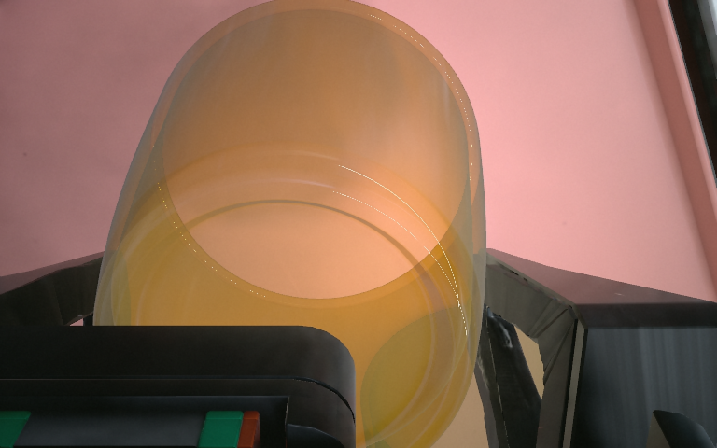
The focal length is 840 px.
**the depth at the surface at (497, 188)? Round it.**
26 centimeters

**the depth at the surface at (655, 171)? Round it.**
26 centimeters

**the depth at the surface at (573, 174)? Round it.**
26 centimeters

**the depth at the surface at (276, 390)? Round it.**
9 centimeters

**the depth at the surface at (552, 202)? Round it.**
27 centimeters

**the depth at the surface at (105, 78)? Round it.**
25 centimeters

**What's the distance to the surface at (61, 4) from the camera position? Round it.**
24 centimeters

